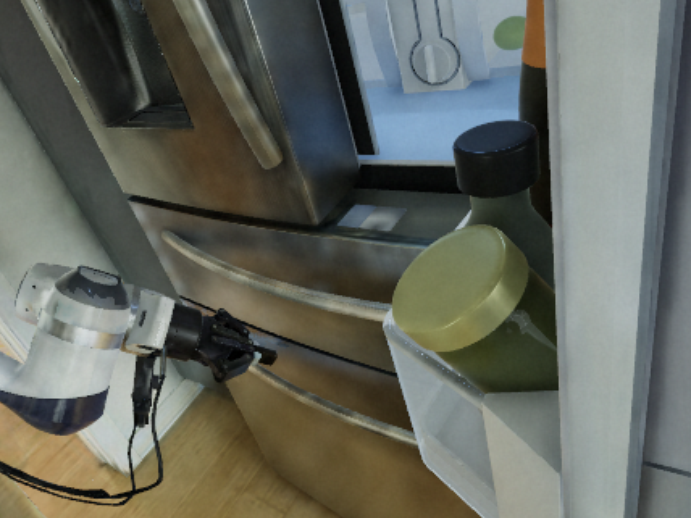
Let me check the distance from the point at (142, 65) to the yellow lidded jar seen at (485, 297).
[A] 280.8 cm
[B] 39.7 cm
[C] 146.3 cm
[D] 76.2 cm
D
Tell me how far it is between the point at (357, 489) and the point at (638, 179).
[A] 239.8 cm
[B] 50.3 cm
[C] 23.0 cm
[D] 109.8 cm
D
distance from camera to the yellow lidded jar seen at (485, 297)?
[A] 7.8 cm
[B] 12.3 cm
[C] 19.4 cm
C
